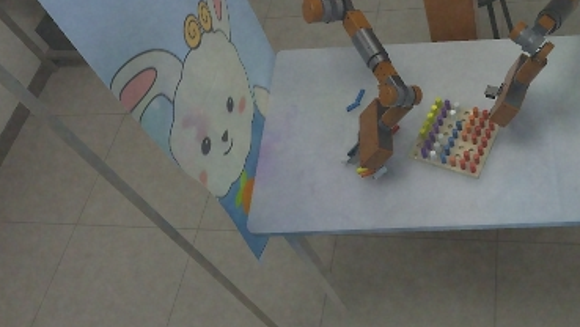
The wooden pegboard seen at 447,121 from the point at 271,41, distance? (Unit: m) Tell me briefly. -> Around 1.66m, point to point.
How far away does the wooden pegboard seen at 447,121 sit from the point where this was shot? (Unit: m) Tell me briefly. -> 1.57m.
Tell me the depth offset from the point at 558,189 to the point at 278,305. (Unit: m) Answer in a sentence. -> It's 0.91m farther away.
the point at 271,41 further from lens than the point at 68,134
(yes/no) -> yes
